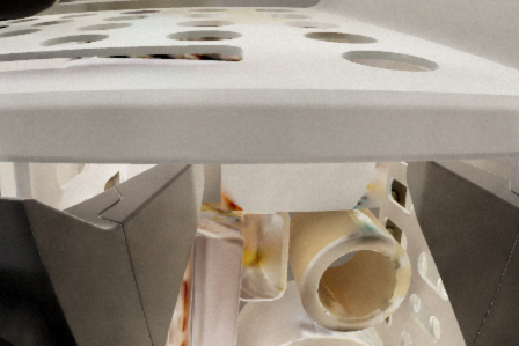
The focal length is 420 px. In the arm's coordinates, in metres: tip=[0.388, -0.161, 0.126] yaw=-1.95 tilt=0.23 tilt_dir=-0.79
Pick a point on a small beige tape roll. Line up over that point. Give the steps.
Small beige tape roll: at (324, 293)
Where the gripper would land: (291, 145)
Gap right in the picture ≈ 0.013 m
Gap up in the picture ≈ -0.056 m
Picture right, in the arm's axes = (cos(yaw), sin(yaw)) = (cos(-1.95), sin(-1.95)) = (-0.370, -0.929)
Picture up, in the arm's axes = (-sin(yaw), cos(yaw)) = (0.929, -0.370)
Move = gap right × picture right + gap up × picture up = 0.013 × (-0.370, -0.929) + (-0.056) × (0.929, -0.370) = (-0.057, 0.009) m
New position = tip + move = (0.388, -0.161) + (-0.057, 0.009) = (0.331, -0.152) m
Length of the move = √((-0.057)² + 0.009²) = 0.058 m
Lined up before moving (within 0.02 m)? 0.058 ≥ 0.02, so no
